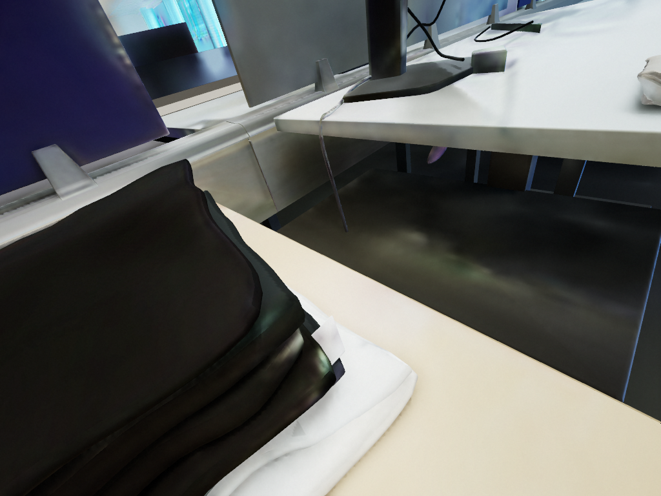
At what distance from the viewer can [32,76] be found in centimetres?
40.0

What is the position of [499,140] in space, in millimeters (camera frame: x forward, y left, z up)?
(290, -179, 114)

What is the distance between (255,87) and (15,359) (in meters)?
0.672

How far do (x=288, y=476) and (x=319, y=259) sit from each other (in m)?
0.173

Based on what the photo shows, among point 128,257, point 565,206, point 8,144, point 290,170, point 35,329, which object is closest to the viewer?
point 35,329

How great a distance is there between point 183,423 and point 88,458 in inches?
0.99

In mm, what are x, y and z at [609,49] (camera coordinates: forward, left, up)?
(437, -443, 316)

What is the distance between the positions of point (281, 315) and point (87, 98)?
0.575 m

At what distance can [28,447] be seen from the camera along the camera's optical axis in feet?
0.228

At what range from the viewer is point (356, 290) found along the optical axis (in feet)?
0.748

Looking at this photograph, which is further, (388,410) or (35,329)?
(388,410)

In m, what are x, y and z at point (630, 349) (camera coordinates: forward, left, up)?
(0.320, -0.349, -0.118)

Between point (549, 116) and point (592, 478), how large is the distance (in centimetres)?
29.9

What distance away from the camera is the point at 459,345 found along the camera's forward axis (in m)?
0.172

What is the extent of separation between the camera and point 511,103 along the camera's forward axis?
334 millimetres

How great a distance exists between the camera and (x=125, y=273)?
12.1 cm

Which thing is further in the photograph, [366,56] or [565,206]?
[366,56]

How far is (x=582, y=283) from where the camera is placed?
1.312 ft

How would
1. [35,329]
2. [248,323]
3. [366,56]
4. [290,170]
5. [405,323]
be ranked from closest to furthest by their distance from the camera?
[248,323] → [35,329] → [405,323] → [290,170] → [366,56]

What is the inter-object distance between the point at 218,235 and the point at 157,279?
3.0 centimetres

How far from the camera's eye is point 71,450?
0.227ft

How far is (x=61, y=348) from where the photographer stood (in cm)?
9.3

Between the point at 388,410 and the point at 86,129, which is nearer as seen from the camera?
the point at 388,410
